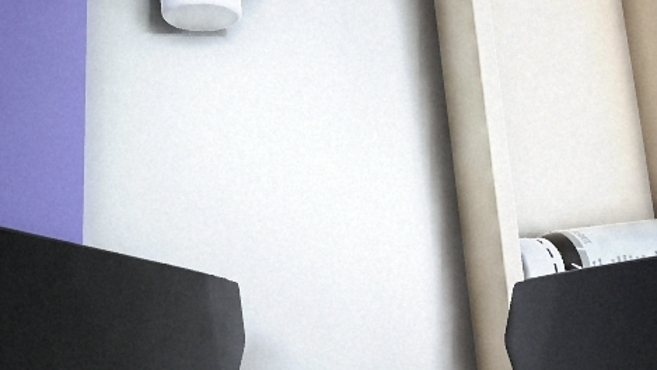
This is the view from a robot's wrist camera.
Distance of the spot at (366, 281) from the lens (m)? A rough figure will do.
0.18 m
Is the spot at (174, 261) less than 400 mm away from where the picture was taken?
yes
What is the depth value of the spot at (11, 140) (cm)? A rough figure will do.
15 cm
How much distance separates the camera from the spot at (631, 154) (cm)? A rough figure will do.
21 cm
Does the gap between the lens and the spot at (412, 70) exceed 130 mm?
yes
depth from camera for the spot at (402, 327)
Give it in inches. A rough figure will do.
7 in
